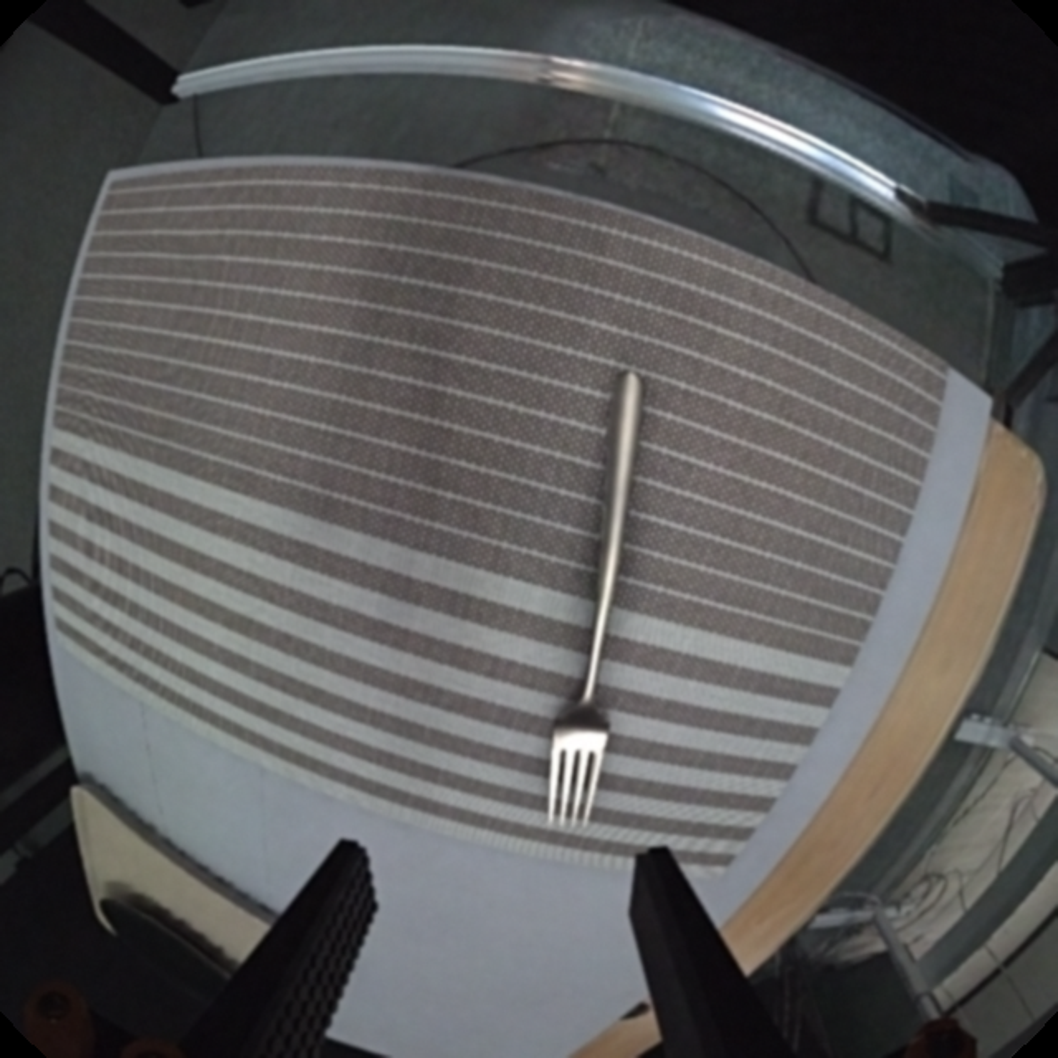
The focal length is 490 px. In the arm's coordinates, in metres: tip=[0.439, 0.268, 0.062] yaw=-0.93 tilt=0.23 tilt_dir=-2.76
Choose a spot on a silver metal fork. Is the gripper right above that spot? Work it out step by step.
Silver metal fork: at (574, 729)
Where the gripper would land: (528, 675)
Error right in the image ≈ 0.019 m
Error up in the image ≈ -0.026 m
Image right, in the arm's axes = (cos(yaw), sin(yaw)) = (cos(-0.93), sin(-0.93)) = (0.598, -0.802)
Image up, in the arm's axes = (-sin(yaw), cos(yaw)) = (0.802, 0.598)
Move = error right · image right + error up · image up = 0.019 · (0.598, -0.802) + (-0.026) · (0.802, 0.598) = (-0.009, -0.031) m
Target = tip + move = (0.439, 0.268) + (-0.009, -0.031) = (0.430, 0.237) m
Distance to move = √((-0.009)² + (-0.031)²) = 0.032 m
Lined up (within 0.02 m)? 0.032 ≥ 0.02, so no
